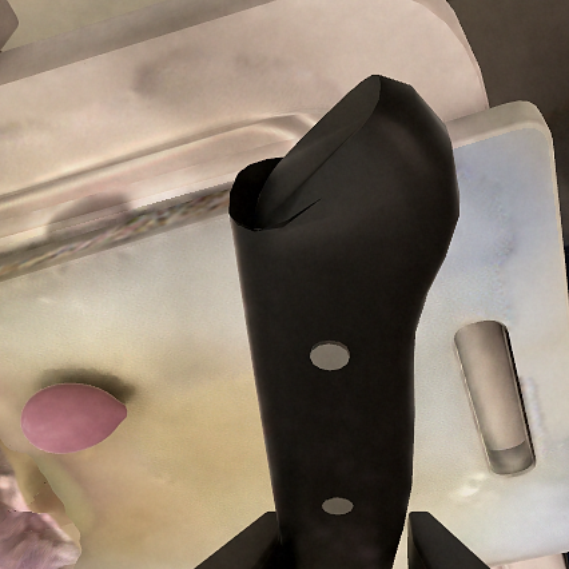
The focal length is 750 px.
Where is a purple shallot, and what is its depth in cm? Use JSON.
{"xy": [94, 420], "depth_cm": 22.8}
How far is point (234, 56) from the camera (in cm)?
18.6
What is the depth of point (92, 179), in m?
0.213
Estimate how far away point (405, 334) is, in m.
0.091
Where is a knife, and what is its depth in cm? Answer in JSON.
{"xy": [375, 156], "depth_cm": 7.4}
